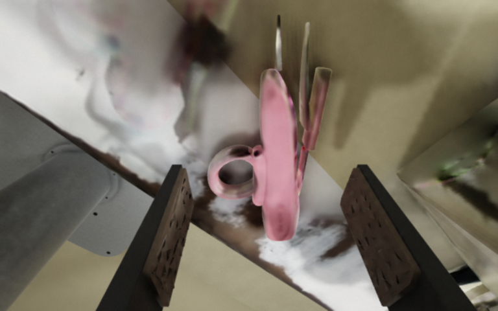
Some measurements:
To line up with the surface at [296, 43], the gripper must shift right.
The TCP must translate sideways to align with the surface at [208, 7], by 1.0 in to the left.
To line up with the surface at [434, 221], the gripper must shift right.
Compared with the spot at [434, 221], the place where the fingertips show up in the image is higher.
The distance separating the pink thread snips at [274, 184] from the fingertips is 0.5 in.
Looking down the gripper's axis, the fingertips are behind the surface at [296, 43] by 1.5 in.
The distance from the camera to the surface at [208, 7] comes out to 3.7 in.
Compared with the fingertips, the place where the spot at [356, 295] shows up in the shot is lower.
